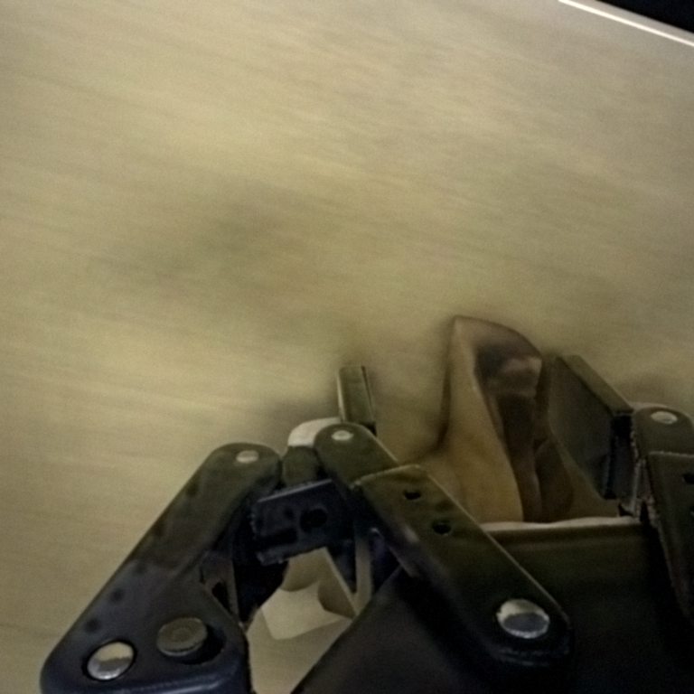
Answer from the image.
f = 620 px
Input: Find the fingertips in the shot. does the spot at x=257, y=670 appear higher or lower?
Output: Lower.
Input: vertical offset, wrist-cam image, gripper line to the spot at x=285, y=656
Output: 115 millimetres down.
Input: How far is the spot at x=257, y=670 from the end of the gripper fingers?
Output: 139 millimetres.
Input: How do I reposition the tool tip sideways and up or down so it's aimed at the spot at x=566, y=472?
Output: 37 millimetres right, 31 millimetres down.
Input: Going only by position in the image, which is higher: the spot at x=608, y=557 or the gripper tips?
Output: The gripper tips.
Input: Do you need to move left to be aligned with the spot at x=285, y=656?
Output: Yes.
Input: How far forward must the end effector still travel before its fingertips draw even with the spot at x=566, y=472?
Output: 6 millimetres.
